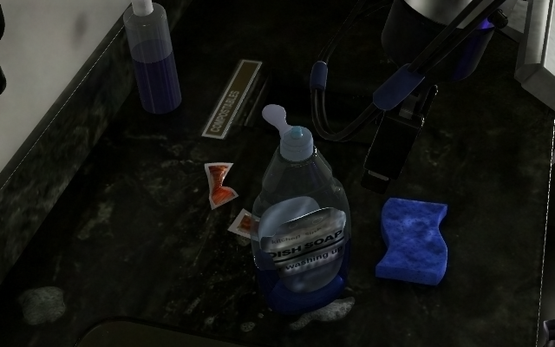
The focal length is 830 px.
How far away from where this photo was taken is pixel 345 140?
57.7 centimetres

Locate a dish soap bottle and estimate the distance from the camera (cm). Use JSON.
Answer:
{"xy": [311, 223], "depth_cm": 82.3}

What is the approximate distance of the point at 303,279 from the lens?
871 mm

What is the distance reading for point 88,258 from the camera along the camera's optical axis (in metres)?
0.986

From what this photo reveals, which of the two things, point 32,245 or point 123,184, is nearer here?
point 32,245

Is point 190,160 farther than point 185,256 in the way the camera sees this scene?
Yes

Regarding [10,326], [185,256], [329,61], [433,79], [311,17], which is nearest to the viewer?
[433,79]

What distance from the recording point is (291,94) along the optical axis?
135.7 cm

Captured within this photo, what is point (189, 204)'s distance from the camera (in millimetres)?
1041

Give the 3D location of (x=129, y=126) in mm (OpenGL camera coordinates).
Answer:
(-208, 66, -1163)

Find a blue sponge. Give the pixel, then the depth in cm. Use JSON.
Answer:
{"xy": [420, 240], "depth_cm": 94.5}

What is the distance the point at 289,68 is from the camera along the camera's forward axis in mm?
1240

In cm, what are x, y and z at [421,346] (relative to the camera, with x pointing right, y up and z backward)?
(15.1, -18.0, -86.4)

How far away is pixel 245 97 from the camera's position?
119.4 cm

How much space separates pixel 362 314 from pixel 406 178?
222 mm

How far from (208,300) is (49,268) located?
7.89 inches

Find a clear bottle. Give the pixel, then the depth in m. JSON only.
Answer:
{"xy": [158, 46], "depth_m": 1.100}

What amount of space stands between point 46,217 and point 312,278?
37.2cm

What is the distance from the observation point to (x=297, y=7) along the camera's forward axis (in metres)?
1.362
